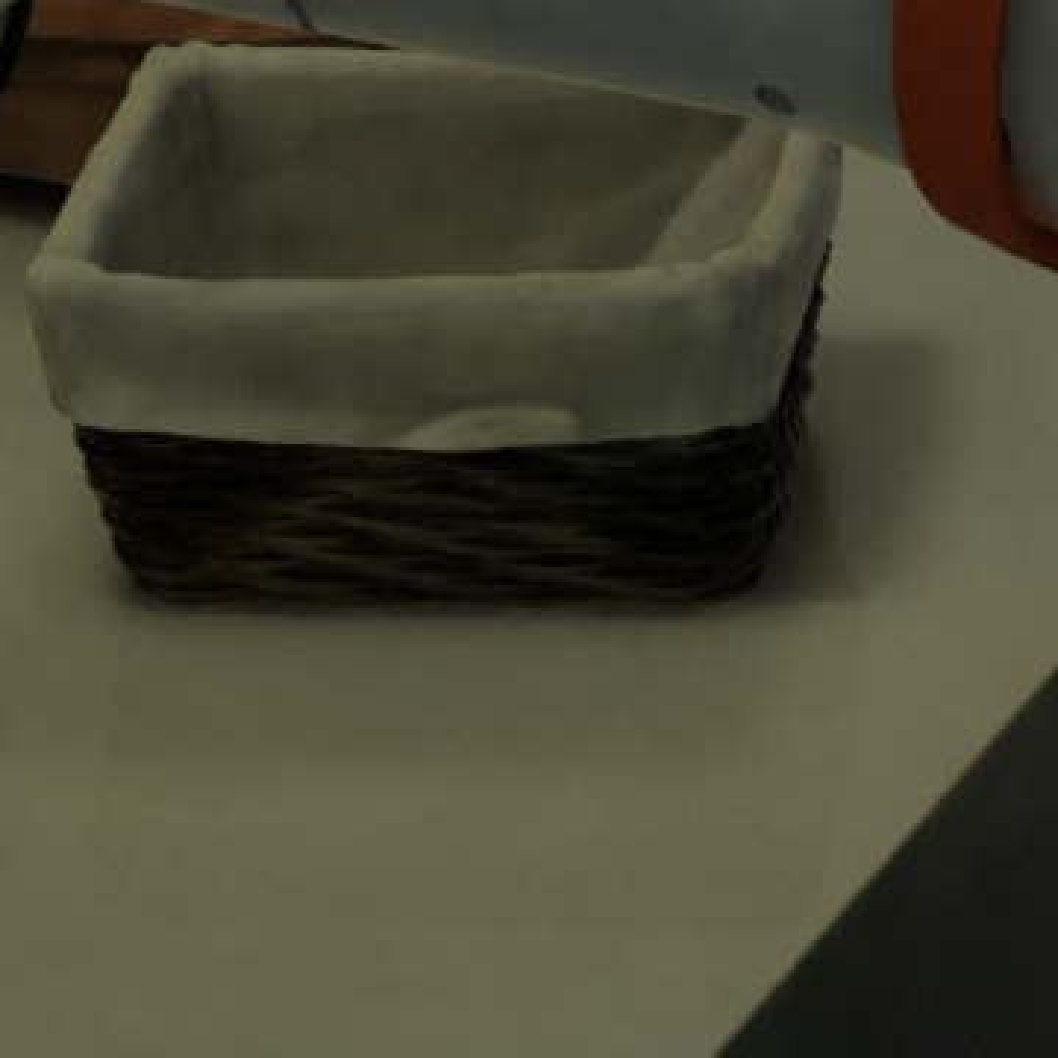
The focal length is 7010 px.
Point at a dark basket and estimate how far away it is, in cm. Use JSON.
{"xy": [415, 251], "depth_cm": 180.0}
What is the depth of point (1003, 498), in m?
1.74
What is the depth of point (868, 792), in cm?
160.9
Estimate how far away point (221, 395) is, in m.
1.68
